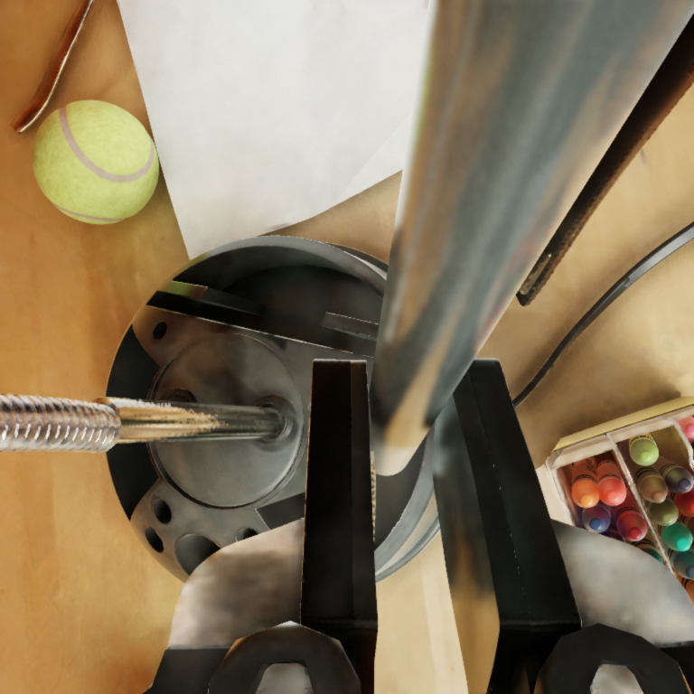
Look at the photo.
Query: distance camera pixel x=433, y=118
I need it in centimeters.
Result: roughly 3.0 centimetres
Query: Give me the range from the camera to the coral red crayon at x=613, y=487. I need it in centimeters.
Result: roughly 19.2 centimetres
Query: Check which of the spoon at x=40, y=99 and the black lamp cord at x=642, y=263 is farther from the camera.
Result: the spoon
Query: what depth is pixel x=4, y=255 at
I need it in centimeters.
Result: roughly 41.2 centimetres
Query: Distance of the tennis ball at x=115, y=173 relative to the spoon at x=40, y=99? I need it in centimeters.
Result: roughly 11.9 centimetres
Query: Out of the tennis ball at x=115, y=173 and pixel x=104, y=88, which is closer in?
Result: the tennis ball at x=115, y=173
